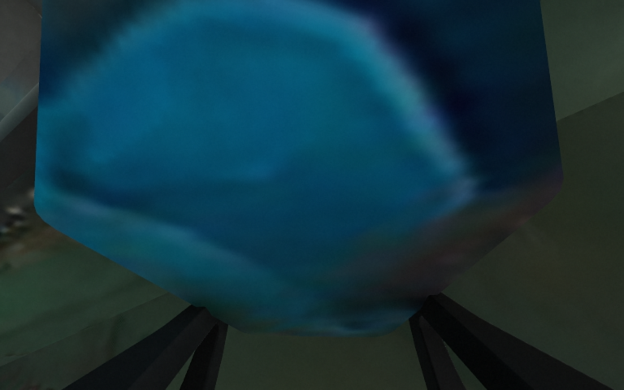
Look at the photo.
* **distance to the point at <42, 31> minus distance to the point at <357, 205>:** -0.024 metres.
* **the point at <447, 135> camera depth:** 0.047 metres.
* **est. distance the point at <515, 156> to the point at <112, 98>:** 0.067 metres.
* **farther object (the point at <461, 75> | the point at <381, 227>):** The point at <381, 227>.
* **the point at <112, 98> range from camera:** 0.040 metres.
